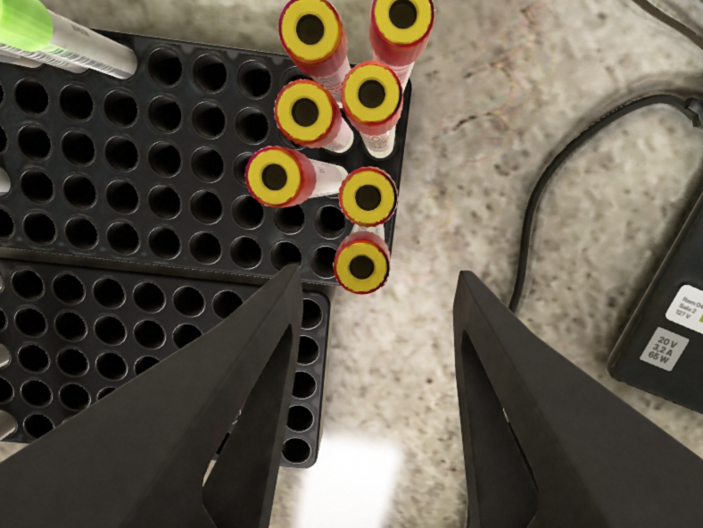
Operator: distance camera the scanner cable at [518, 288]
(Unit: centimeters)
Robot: It's about 21.8 centimeters away.
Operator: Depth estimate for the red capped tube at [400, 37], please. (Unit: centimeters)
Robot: The red capped tube at [400, 37] sits about 10.3 centimeters away.
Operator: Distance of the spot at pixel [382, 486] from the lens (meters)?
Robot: 0.252 meters.
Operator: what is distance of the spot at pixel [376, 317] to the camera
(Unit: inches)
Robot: Its depth is about 9.1 inches.
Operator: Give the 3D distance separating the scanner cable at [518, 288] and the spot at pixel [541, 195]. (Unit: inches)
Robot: That's roughly 1.8 inches.
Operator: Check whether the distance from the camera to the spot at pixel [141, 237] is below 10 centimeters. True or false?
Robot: False.
